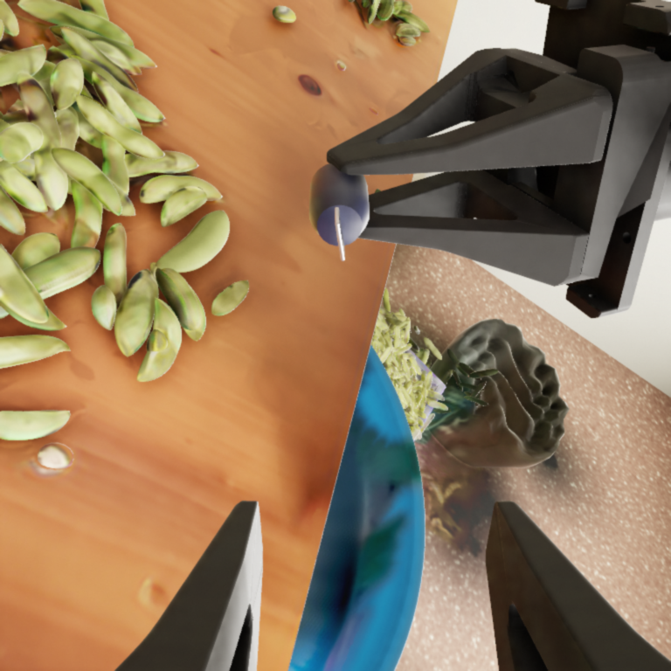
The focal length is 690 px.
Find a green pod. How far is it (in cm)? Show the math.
Pixel: (207, 241)
Edge pixels: (187, 235), (210, 260)
Span in the image = √((210 − 187)² + (260 − 235)²) = 34 px
True span ≈ 1.5 cm
Distance = focal length × true span / span in the image = 690 × 1.5 / 34 = 30.4 cm
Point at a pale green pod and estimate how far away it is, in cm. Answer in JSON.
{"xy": [35, 422], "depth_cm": 23.5}
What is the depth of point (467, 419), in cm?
128.5
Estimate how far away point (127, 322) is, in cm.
26.8
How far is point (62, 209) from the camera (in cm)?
28.3
